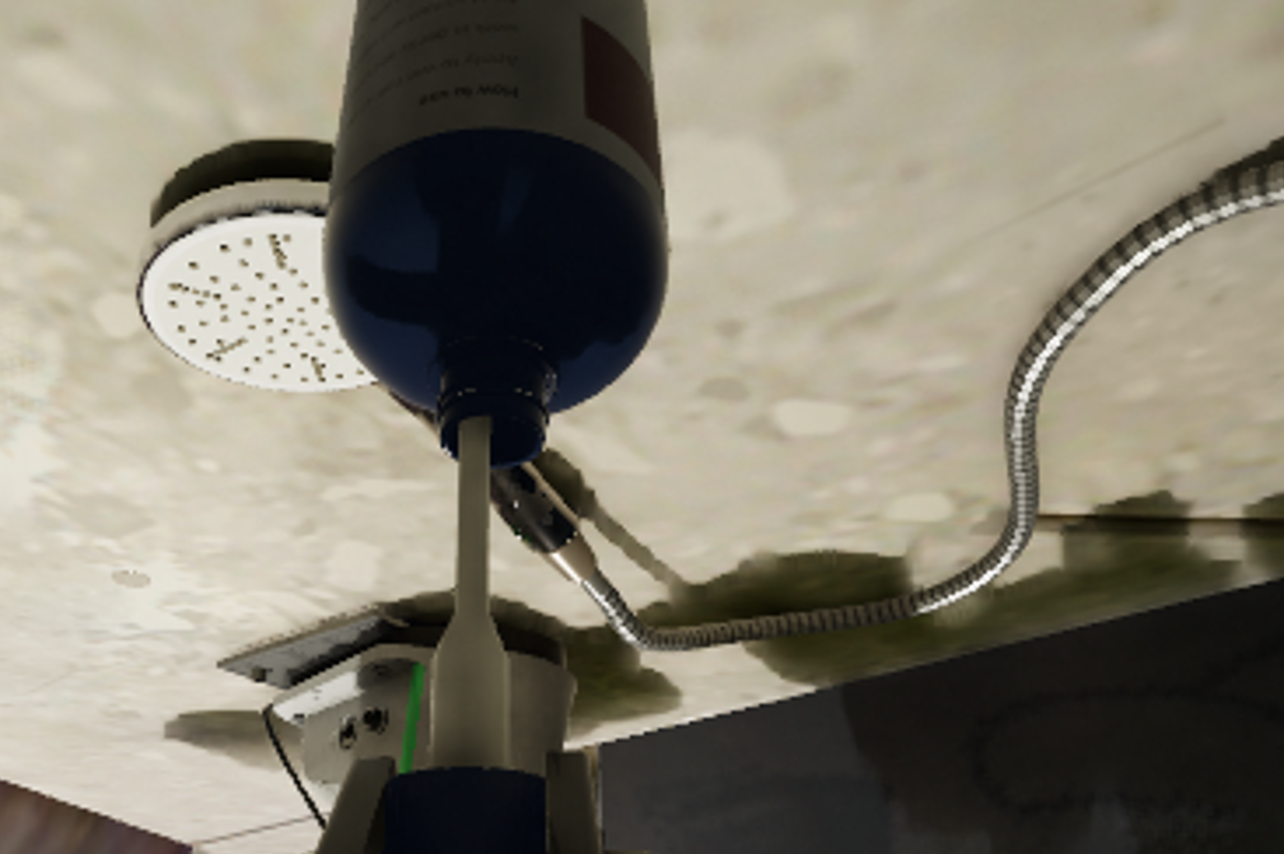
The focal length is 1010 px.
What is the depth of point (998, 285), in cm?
39.3
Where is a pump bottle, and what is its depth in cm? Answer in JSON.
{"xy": [533, 239], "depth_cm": 17.8}
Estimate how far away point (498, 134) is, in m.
0.181
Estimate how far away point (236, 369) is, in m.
0.402
